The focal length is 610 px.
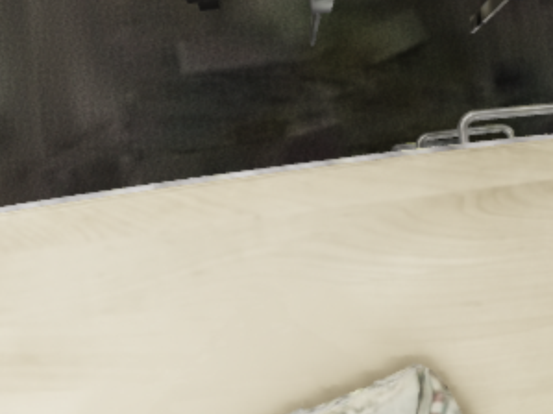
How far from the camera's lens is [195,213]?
33.0cm

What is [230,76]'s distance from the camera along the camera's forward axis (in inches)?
47.64

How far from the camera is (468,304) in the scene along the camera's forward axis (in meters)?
0.330

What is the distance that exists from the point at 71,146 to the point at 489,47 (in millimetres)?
902

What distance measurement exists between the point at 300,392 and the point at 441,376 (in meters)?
0.081

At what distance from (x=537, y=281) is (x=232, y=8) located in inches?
40.08

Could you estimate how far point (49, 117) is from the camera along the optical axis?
3.967 ft

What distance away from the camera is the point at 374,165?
0.330 meters

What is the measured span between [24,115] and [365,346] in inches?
42.88

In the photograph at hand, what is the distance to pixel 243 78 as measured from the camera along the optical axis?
121.0 centimetres

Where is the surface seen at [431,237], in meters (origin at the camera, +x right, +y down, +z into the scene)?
(0.086, 0.017, 0.330)

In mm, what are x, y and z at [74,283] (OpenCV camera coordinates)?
(-114, 43, 330)

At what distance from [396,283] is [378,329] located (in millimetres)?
28

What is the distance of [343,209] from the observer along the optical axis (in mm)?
330

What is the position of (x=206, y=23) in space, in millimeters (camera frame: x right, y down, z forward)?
(-141, -379, 1210)

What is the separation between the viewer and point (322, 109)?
1211 millimetres

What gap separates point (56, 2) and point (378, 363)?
3.792 ft

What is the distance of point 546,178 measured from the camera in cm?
33.1
